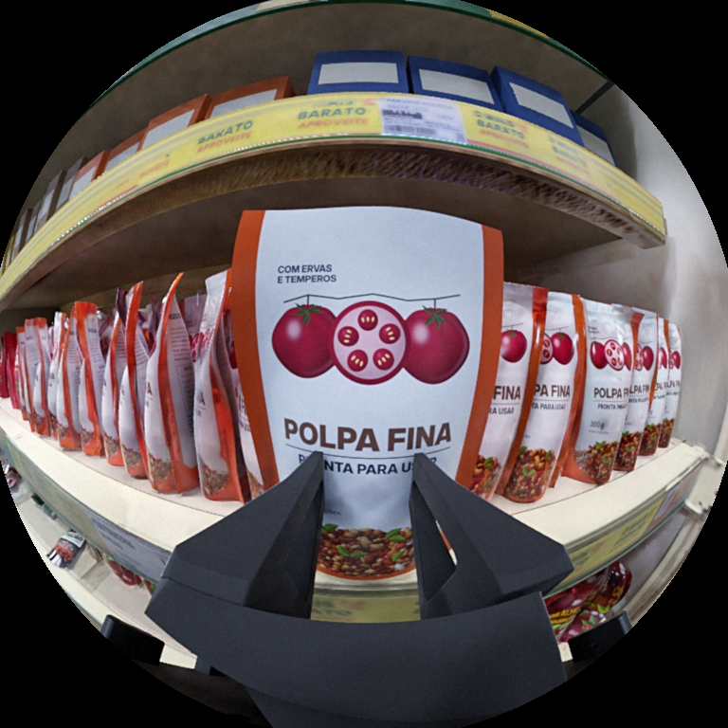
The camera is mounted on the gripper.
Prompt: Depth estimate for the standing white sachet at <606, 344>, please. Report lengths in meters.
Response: 0.169 meters.

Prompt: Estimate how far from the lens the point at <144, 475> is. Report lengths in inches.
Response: 6.6 inches.

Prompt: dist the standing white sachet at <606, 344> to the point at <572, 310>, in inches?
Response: 2.1 inches.

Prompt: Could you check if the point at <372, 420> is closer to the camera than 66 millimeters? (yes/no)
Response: No.

